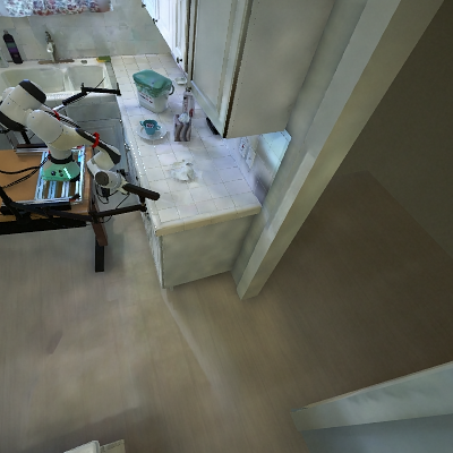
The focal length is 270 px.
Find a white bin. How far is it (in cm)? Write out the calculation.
Position in the image: (153, 94)
Edges: (141, 106), (159, 73)
Size in the image = √((159 - 141)² + (106 - 73)²) = 38 px
Physical size ≈ 25.8 cm
Distance from the camera = focal length · physical size / size in the image = 270 · 25.8 / 38 = 183.3 cm
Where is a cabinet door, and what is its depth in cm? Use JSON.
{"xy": [212, 26], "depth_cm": 99.5}
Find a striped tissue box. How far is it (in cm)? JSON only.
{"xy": [182, 133], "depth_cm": 181.7}
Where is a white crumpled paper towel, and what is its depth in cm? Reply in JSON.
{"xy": [181, 176], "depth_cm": 165.2}
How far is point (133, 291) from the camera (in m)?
2.184
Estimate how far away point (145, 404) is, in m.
1.756
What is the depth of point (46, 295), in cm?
210.5
